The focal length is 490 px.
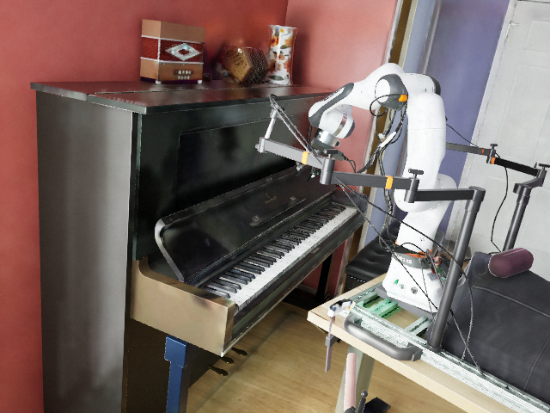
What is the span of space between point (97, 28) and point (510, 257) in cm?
147.2

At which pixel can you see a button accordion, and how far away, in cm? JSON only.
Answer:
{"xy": [180, 55], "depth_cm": 182.6}

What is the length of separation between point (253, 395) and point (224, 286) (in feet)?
2.908

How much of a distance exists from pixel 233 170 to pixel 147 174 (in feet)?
1.713

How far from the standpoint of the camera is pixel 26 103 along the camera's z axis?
4.656ft

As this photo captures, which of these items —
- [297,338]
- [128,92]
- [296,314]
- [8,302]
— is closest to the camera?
[128,92]

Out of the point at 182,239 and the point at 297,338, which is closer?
the point at 182,239

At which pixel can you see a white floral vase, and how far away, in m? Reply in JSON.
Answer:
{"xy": [275, 49], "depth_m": 2.448}

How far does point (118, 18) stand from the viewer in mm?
1646

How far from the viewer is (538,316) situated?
132.3cm

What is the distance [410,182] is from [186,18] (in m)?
1.318

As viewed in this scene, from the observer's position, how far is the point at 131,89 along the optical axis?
1.537 m

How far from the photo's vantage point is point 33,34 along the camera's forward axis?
138.1 centimetres

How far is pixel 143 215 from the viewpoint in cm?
140.2

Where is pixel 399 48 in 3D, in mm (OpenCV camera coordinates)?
(803, -1020, 3154)

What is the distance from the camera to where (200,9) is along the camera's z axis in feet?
6.675

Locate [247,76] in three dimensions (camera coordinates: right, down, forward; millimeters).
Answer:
(-120, -579, 2169)

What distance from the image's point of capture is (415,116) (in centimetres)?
145.1

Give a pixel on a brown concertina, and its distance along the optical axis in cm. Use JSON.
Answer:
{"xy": [246, 70], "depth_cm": 213.6}

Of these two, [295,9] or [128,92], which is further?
[295,9]

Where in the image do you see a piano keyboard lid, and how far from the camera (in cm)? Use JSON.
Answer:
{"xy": [259, 201], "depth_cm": 196.2}

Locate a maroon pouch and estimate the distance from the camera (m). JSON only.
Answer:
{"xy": [500, 263], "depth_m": 1.434}
